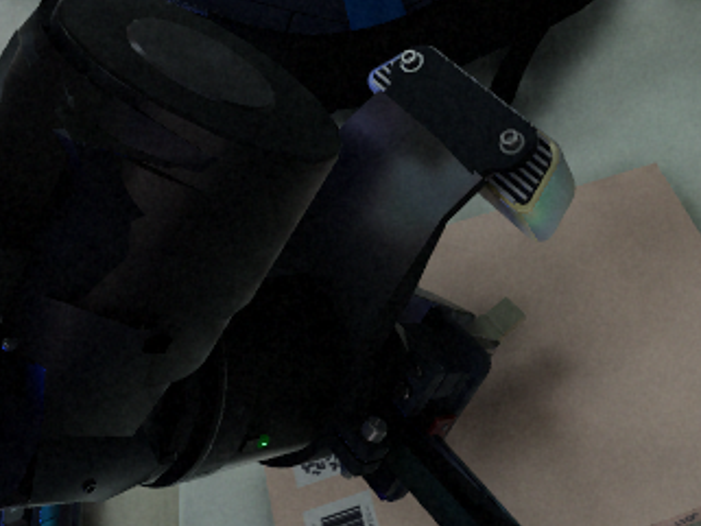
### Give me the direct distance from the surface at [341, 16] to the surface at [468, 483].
about 33.3 cm

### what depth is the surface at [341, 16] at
about 51.3 cm

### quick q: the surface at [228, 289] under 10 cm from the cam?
no

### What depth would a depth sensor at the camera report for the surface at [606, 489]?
about 33.2 cm

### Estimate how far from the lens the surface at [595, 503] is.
about 33.0 cm

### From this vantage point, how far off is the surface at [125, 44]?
about 16.7 cm

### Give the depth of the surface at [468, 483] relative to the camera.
about 25.5 cm

